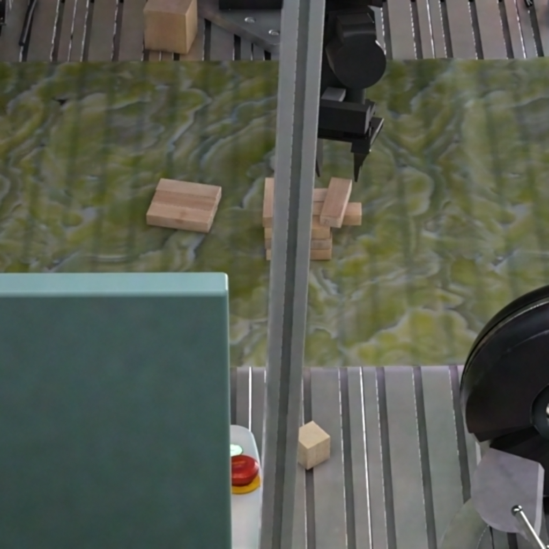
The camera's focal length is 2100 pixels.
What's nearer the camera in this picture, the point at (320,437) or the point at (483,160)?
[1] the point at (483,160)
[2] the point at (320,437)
2
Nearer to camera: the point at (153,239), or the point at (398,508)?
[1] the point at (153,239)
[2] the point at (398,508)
2
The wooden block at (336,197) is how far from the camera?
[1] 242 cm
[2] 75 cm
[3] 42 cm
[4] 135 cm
1
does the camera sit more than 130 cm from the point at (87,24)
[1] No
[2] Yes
2
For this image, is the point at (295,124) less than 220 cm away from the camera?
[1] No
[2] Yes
2
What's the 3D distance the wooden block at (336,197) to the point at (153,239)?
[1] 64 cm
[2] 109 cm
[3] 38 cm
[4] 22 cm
4
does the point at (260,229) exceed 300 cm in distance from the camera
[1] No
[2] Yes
1
